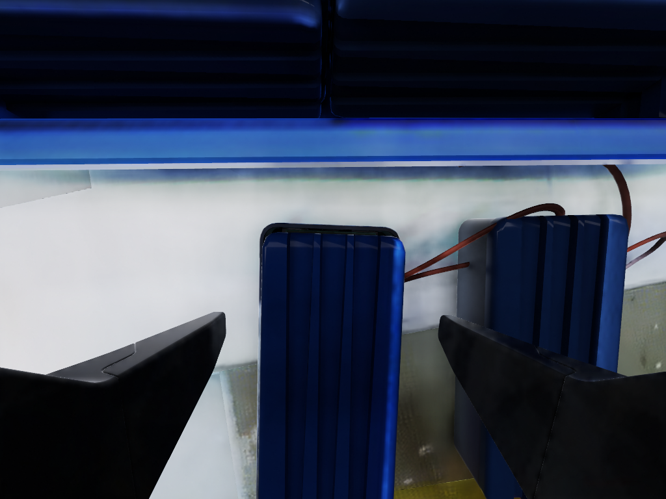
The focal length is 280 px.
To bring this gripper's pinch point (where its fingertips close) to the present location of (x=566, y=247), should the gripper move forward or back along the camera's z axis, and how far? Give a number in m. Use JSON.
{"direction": "forward", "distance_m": 0.019}

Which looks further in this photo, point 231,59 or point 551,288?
point 551,288

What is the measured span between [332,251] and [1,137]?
0.378 ft

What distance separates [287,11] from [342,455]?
174 mm

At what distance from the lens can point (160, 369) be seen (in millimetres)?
68

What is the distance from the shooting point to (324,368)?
0.127m

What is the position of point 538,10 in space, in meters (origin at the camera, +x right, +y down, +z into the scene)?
(0.067, -0.078, 0.089)

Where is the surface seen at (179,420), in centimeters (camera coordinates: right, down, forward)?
(-4.3, 4.8, 7.7)

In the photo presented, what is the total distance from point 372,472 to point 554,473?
8.6 cm

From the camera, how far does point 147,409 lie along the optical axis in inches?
2.53

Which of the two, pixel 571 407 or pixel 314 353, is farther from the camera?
pixel 314 353

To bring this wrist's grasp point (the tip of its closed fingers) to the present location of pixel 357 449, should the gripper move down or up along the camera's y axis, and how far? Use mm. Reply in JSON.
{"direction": "down", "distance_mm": 63}

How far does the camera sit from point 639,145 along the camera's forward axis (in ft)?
0.318

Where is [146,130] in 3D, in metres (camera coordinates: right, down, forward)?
(-0.059, -0.038, 0.088)

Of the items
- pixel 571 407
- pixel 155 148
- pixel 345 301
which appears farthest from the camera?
pixel 345 301

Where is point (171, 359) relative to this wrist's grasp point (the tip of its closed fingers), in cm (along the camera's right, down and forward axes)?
(-4.3, -0.2, -3.9)

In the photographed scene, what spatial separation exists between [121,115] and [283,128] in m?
0.100

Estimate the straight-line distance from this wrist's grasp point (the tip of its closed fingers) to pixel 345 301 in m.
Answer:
0.015

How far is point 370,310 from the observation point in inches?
4.92

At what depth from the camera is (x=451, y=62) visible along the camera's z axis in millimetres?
112

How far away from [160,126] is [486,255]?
0.477 ft

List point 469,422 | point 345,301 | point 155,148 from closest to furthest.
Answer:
1. point 155,148
2. point 345,301
3. point 469,422

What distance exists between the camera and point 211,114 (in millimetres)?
135

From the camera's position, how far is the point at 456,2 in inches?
3.39

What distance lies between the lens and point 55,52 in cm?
10.0

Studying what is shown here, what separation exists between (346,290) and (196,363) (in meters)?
0.063
